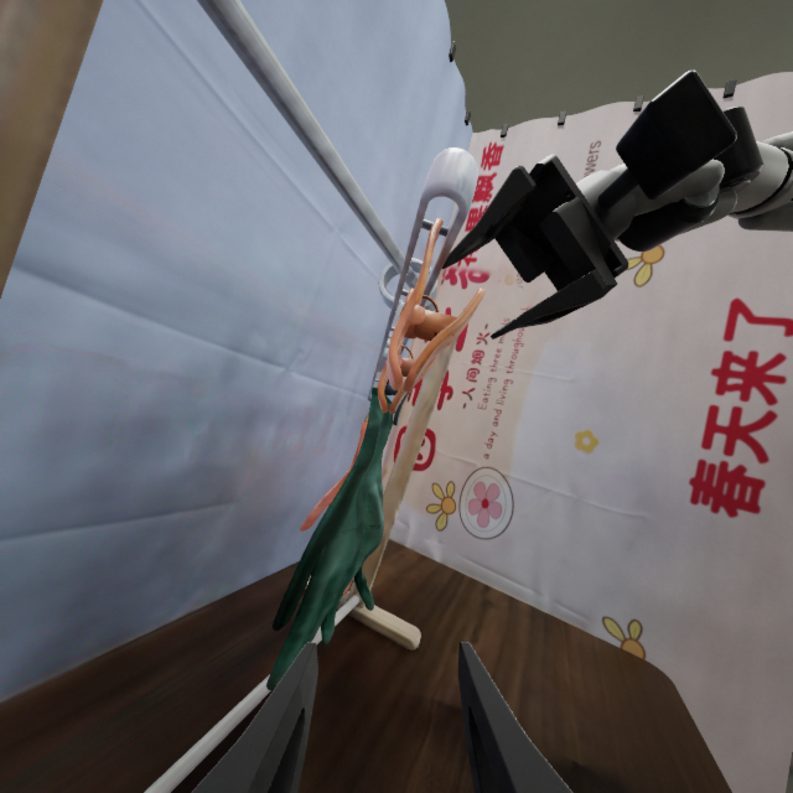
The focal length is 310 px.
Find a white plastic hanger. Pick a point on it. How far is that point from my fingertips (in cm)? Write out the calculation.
Where the fingertips would meet: at (388, 654), depth ≈ 10.4 cm
White plastic hanger: at (447, 176), depth ≈ 9.7 cm
Forward = object depth − fingertip depth = 9.7 − 10.4 = -0.7 cm
Right of the fingertips ≈ 1.9 cm
Down from the fingertips ≈ -15.7 cm
Straight-line distance = √(forward² + right² + down²) = √((-0.7)² + 1.9² + (-15.7)²) = 15.8 cm
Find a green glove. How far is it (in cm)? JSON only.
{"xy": [358, 509], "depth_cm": 22.7}
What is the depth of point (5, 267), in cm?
8.1
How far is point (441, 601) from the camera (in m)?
0.557
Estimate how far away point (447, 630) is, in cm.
48.5
